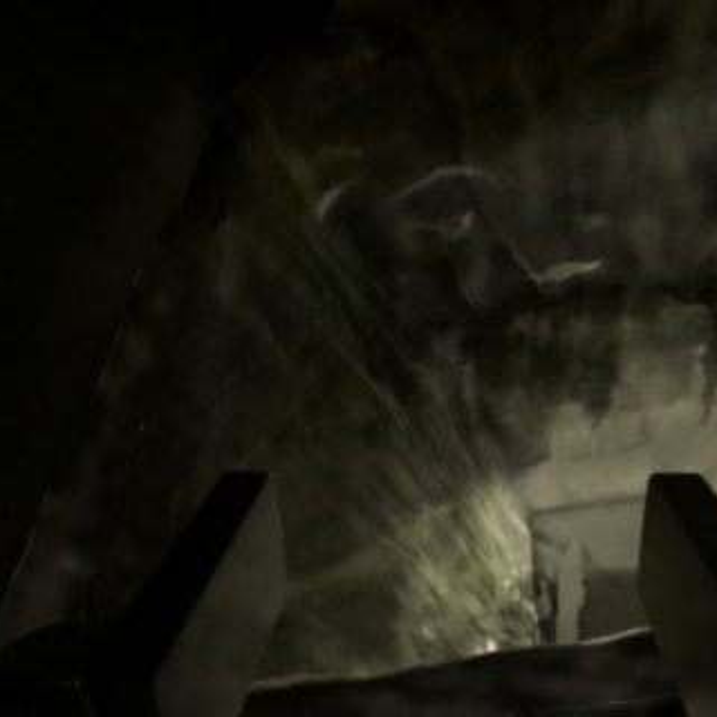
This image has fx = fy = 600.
* **end effector advance needed to reach the point at (274,346):** 0.212 m
* **the point at (274,346) sideways correction:** Left: 0.090 m
* **forward gap from fingertips along the gripper's axis to the point at (406,77):** 0.337 m
* **the point at (406,77) left or right of hand:** Left
* **measured fingertip distance to the point at (711,240):** 0.400 m
